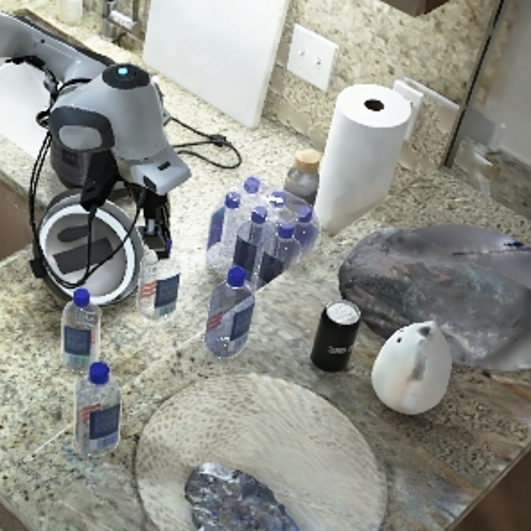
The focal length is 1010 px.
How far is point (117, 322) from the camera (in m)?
1.923
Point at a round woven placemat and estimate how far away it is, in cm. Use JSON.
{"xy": [232, 417], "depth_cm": 162.5}
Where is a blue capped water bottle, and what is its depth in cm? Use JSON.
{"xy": [219, 332], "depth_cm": 166.3}
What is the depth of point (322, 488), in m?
1.540
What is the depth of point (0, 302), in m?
1.942
